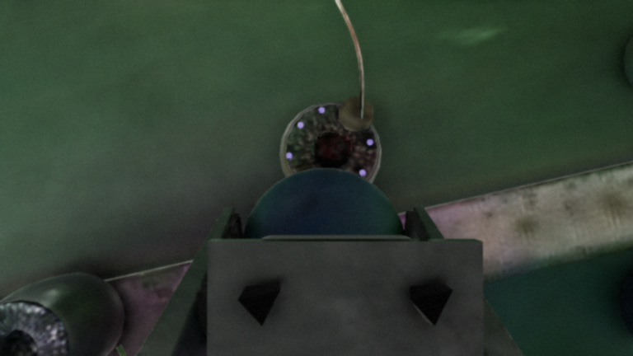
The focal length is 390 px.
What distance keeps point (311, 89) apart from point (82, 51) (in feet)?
0.451

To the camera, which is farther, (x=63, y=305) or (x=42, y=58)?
(x=42, y=58)

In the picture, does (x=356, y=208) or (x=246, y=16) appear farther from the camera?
(x=246, y=16)

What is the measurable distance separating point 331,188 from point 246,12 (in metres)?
0.148

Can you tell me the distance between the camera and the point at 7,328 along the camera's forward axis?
16.7cm

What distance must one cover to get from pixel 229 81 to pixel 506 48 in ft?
0.541

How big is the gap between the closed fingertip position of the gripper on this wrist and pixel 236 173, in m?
0.097

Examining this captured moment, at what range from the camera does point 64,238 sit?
0.739 feet

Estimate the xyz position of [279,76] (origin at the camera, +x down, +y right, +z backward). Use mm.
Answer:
(-60, -22, -229)

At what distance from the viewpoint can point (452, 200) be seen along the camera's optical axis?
227 millimetres

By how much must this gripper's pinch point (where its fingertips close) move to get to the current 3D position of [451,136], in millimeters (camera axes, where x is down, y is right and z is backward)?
(-45, 76, -81)

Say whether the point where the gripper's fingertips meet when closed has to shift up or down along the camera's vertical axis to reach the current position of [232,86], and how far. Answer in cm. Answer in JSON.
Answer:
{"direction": "up", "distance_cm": 7.4}

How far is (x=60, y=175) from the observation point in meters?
0.227

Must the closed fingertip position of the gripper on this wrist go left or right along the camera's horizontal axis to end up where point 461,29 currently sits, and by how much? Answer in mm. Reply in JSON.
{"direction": "right", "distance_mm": 83}

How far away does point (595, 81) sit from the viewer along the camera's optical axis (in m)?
0.230

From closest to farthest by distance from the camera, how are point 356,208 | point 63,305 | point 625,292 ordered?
1. point 356,208
2. point 63,305
3. point 625,292

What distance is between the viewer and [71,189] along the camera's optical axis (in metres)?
0.226

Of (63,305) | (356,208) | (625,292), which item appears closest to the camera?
(356,208)

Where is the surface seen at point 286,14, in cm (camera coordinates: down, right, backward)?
(-9.7, -1.8, -23.1)

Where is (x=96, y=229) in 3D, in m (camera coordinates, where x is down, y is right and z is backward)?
(0.030, -0.127, -0.225)

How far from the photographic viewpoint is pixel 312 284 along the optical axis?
38 millimetres

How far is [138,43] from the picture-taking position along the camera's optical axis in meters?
0.230

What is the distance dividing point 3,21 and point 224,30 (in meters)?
0.131

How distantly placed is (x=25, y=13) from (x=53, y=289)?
0.542 ft

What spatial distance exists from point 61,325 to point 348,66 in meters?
0.193

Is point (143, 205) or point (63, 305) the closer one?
point (63, 305)

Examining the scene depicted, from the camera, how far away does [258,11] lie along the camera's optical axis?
231 mm
